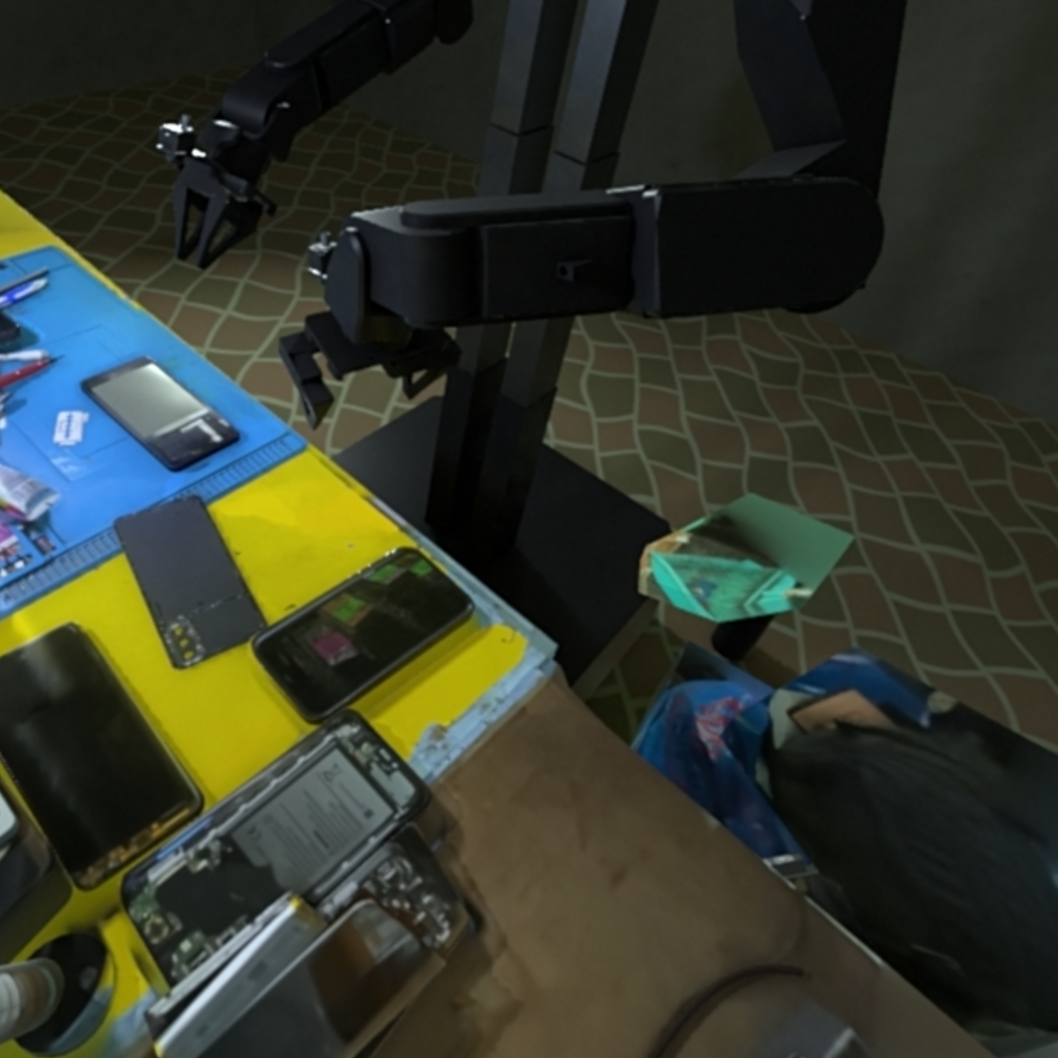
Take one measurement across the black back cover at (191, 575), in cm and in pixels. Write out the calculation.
Physical span ≈ 7.3 cm
Endpoints: (142, 597), (232, 558)
Apparent span = sqrt((232 - 142)^2 + (597 - 558)^2) = 98 px
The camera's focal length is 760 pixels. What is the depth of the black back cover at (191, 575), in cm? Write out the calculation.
Depth = focal length * physical span / apparent span = 760 * 7.3 / 98 = 56.6 cm
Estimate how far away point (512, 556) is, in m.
1.318
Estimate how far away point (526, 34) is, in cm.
81.5
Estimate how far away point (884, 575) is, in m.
1.744
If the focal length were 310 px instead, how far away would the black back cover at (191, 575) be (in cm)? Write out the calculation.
Depth = focal length * physical span / apparent span = 310 * 7.3 / 98 = 23.1 cm
